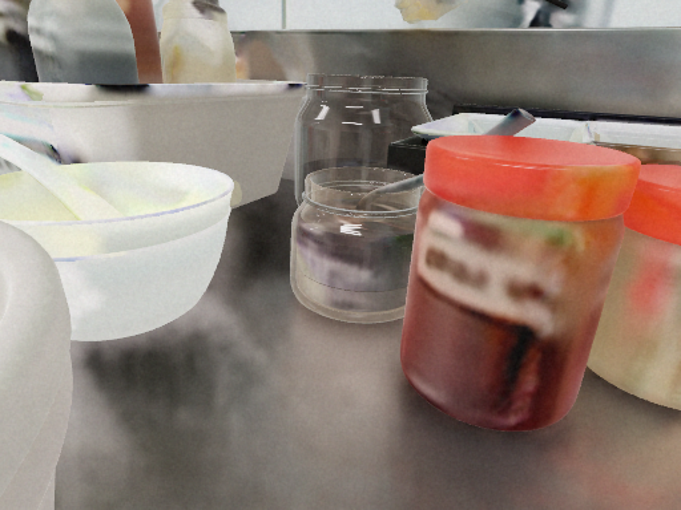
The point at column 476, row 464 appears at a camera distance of 13.1 centimetres.
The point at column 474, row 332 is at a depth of 13.2 centimetres.
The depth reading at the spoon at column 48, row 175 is 20.7 centimetres.
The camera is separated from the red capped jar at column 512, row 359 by 13.0 centimetres.
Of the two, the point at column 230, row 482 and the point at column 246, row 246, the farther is the point at column 246, row 246.
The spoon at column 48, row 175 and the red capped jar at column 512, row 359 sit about 21.8 centimetres from each other.
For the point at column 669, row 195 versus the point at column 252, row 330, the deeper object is the point at column 252, row 330.
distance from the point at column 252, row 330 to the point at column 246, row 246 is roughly 10.2 centimetres
